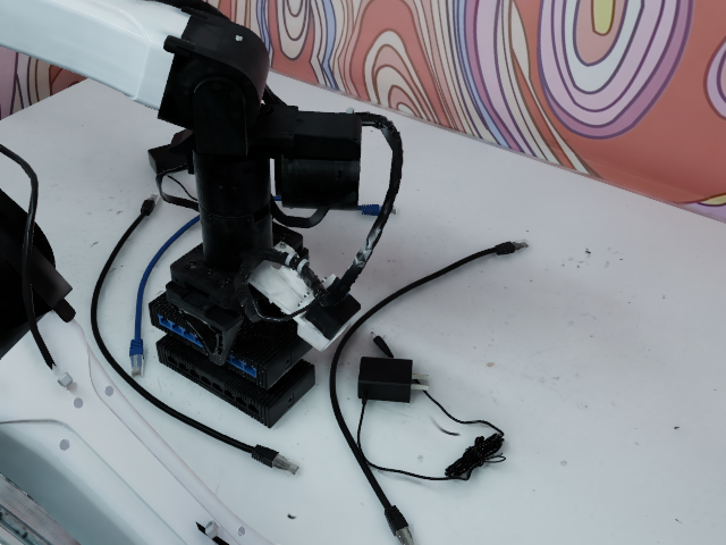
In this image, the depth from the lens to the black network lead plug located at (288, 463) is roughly 0.67 m.
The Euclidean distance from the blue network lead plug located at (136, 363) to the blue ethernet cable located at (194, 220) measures 0.23 m.
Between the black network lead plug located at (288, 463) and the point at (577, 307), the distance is 0.36 m.
